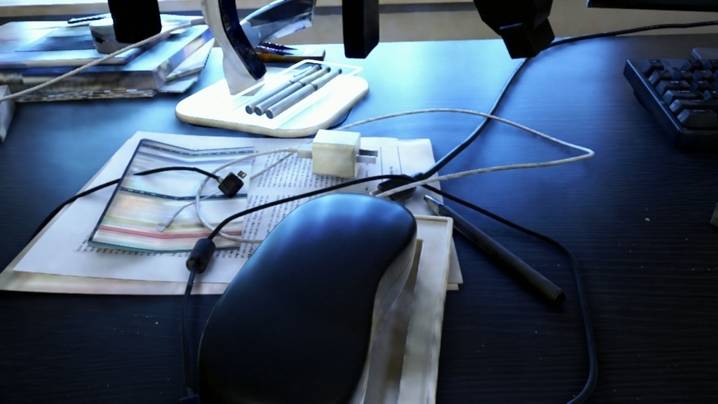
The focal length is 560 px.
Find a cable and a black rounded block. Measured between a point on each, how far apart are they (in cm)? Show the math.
Cable: at (394, 190), depth ≈ 40.4 cm
Black rounded block: at (318, 261), depth ≈ 26.8 cm
Offset across the image ≈ 5.8 cm
Depth offset = 40.4 - 26.8 = 13.6 cm
Distance = √(offset across the image² + depth offset²) = √(5.8² + 13.6²) = 14.8 cm
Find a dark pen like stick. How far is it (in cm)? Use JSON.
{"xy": [463, 228], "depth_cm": 38.2}
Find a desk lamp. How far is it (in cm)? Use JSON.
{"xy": [197, 111], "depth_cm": 57.8}
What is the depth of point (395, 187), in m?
0.42
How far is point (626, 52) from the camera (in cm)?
73.8
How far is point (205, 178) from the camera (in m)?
0.45
